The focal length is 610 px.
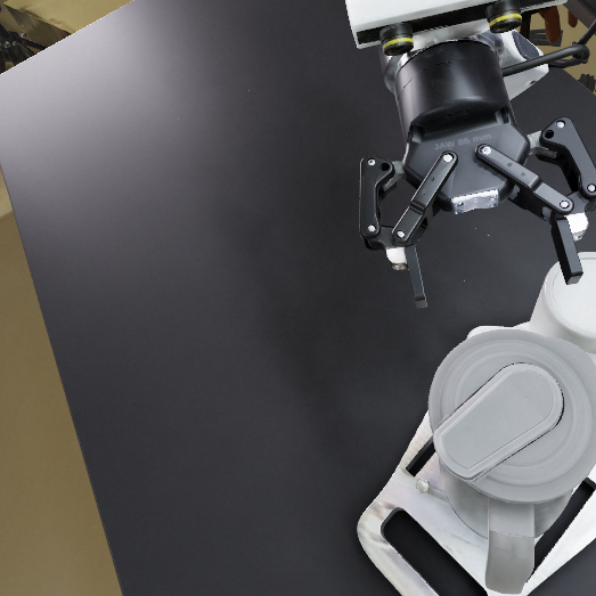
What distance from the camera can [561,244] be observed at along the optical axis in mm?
363

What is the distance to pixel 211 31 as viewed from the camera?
34.76 inches

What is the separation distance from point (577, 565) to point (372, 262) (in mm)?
324

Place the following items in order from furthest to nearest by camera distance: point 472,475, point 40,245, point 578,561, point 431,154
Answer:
point 40,245, point 578,561, point 431,154, point 472,475

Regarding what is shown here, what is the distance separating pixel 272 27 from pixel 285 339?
482 millimetres

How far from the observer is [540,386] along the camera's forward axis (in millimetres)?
314

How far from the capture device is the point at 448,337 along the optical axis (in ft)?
1.987

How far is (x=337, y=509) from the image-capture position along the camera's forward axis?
57.1 cm

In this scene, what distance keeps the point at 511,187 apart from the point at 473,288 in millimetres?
250

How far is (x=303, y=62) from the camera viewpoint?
80.8 centimetres

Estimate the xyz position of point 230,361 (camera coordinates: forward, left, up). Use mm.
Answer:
(656, 71, -64)

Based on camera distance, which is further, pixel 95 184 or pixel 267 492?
pixel 95 184

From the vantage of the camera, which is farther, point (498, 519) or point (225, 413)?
point (225, 413)

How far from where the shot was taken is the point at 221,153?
778mm

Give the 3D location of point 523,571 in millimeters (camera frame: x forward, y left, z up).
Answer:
(330, -116, -138)

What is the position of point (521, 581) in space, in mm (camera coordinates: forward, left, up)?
(340, -118, -147)

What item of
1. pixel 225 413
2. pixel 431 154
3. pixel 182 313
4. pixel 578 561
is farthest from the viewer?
pixel 182 313

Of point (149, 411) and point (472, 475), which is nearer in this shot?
point (472, 475)

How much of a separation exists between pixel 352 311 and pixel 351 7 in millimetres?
359

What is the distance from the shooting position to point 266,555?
573mm

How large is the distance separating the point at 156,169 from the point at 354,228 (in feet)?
0.953

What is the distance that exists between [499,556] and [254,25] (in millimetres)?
777

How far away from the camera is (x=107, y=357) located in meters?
0.697
